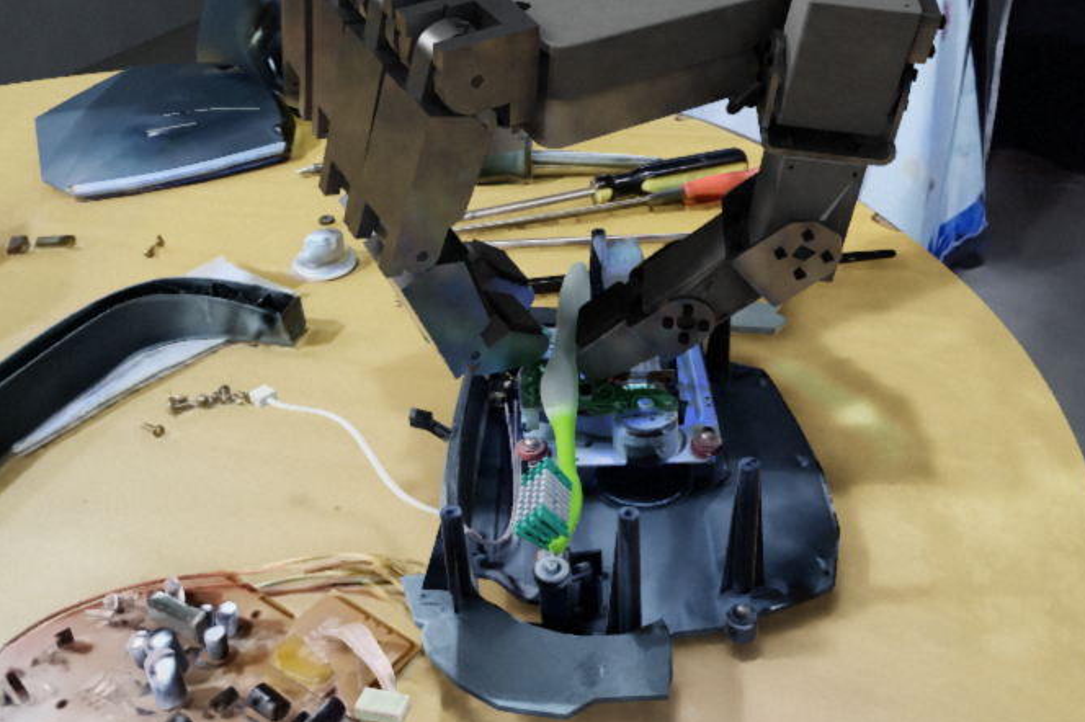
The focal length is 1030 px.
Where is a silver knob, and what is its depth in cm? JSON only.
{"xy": [312, 262], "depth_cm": 53.3}
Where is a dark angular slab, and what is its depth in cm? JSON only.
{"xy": [183, 102], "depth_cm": 70.6}
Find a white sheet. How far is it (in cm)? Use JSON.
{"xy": [111, 383], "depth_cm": 45.8}
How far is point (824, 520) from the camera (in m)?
0.347
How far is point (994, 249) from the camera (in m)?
2.137
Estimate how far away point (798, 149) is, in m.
0.300
